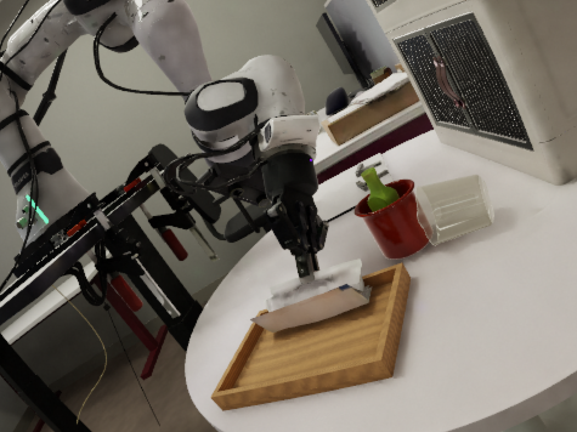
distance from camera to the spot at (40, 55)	83.6cm
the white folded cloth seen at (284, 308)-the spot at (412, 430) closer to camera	the spot at (412, 430)
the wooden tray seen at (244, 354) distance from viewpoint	59.1cm
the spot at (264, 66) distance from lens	67.6cm
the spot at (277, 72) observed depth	66.8cm
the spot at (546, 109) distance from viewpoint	50.5cm
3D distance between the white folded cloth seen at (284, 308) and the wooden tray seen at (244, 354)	9.1cm
